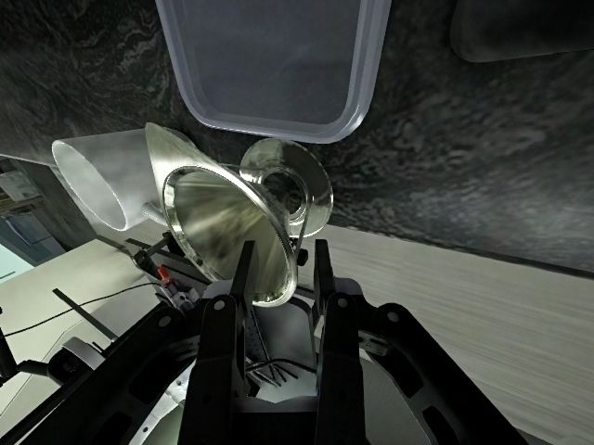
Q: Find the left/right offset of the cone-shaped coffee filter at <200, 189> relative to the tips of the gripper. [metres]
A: 0.060 metres to the left
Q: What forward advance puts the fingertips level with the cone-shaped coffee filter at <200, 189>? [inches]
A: Roughly 1.4 inches
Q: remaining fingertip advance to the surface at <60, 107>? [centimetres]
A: Roughly 24.7 centimetres
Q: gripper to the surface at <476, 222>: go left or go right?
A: Right
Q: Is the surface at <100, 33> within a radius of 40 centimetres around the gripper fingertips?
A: Yes
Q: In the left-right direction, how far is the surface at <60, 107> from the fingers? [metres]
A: 0.339 metres to the left
